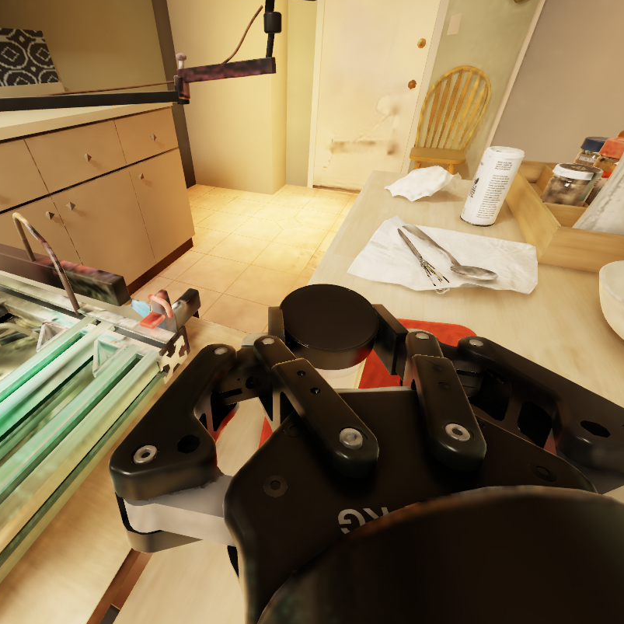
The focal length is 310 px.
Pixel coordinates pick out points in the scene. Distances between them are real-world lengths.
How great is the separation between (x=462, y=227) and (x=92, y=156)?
60.05 inches

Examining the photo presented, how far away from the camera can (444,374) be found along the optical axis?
0.100 meters

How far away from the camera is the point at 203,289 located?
5.992 feet

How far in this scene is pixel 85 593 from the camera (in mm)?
193

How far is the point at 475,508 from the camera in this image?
42 mm

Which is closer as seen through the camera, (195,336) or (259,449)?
(259,449)

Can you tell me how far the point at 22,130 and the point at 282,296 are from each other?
134.4cm

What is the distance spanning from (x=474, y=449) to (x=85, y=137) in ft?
5.566

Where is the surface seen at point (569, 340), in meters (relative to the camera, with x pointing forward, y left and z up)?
(0.334, -0.246, -0.026)

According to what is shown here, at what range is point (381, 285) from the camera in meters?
0.384

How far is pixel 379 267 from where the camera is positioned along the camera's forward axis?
1.347 feet

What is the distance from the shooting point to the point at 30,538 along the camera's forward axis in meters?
0.202

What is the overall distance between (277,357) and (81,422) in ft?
0.740

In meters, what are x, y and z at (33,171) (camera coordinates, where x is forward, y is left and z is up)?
(1.025, 1.069, 0.538)

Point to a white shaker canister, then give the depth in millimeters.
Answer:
(505, 165), 468 millimeters

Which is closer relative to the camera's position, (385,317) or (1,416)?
(385,317)

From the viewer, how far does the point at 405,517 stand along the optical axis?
43 mm

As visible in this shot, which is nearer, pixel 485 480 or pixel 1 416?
pixel 485 480

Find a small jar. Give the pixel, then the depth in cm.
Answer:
[567, 186], 47.3 cm
